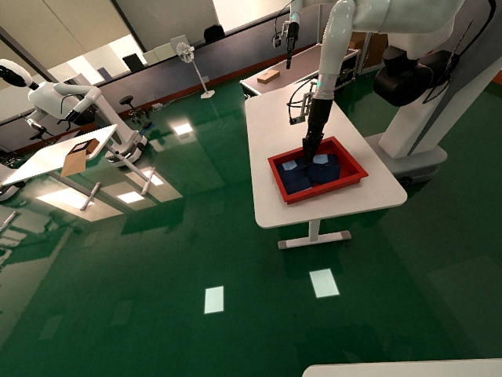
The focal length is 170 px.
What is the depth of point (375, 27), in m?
0.426
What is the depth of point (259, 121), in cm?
119.1
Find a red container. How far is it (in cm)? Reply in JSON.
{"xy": [352, 170], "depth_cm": 72.1}
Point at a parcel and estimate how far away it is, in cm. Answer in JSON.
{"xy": [271, 77], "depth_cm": 211.4}
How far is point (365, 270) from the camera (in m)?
1.127
